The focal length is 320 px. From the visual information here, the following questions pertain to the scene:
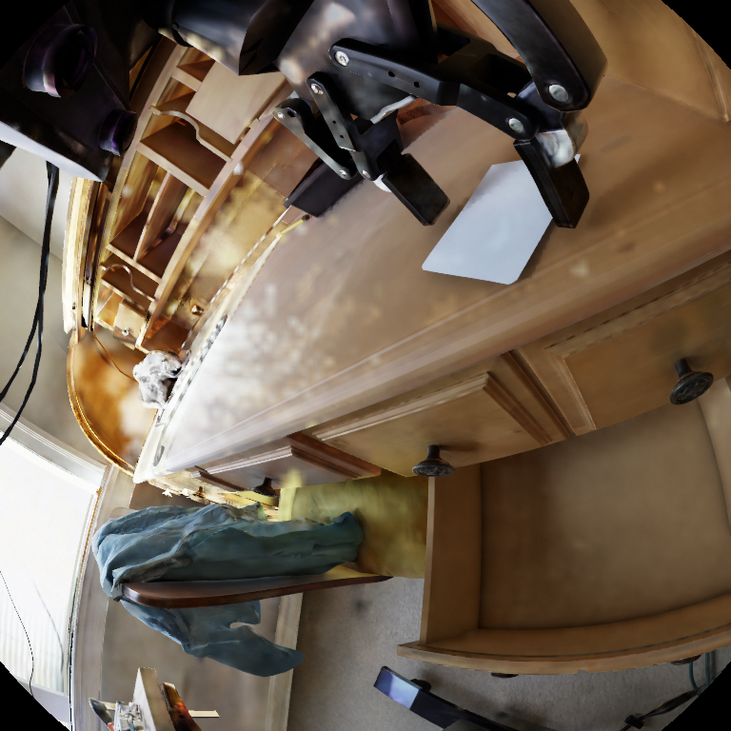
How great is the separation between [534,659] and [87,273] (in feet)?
3.42

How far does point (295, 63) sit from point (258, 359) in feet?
0.79

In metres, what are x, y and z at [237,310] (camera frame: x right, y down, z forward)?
(-0.214, -0.091, 0.508)

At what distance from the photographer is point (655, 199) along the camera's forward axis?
0.238 ft

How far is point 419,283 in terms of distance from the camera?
0.16m

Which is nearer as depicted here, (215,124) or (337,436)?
(337,436)

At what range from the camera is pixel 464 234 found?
144mm

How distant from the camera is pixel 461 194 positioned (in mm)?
170

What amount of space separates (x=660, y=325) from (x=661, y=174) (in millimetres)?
70

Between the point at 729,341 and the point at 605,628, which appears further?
the point at 605,628

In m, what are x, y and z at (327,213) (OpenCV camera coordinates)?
(-0.049, -0.196, 0.385)

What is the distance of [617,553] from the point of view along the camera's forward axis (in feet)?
0.76

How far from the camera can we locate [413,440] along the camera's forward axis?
231 millimetres

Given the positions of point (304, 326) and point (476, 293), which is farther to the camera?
point (304, 326)

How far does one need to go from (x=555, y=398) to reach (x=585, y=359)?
0.167 ft

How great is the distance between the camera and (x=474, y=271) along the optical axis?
0.410 ft

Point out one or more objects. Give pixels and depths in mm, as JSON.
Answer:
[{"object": "roll top desk", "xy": [78, 279], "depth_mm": 511}, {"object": "blue cloth", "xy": [257, 548], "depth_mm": 312}, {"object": "chair", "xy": [197, 592], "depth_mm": 233}, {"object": "small white card", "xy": [493, 238], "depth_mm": 127}]

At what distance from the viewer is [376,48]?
63mm
